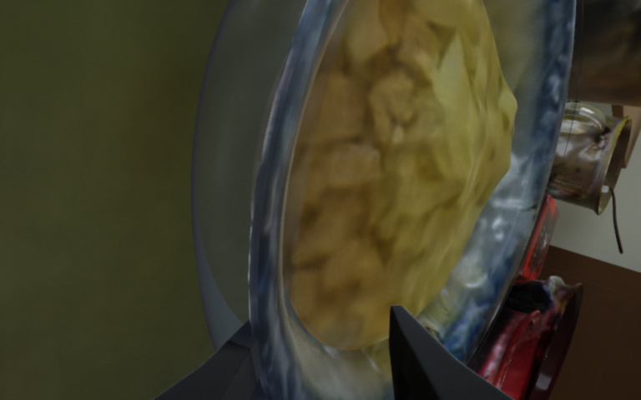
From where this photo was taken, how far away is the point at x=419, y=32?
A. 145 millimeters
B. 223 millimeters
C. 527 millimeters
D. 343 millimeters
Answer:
A
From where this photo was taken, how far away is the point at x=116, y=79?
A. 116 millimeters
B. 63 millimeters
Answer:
A
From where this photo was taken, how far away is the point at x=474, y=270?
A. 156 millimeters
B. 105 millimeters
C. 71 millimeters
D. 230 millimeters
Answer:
D
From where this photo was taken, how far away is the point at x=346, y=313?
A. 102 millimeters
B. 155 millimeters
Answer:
B
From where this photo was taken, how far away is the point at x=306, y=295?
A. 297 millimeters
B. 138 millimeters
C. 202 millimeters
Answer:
B
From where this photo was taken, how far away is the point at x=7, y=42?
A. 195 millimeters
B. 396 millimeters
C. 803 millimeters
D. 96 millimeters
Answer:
D
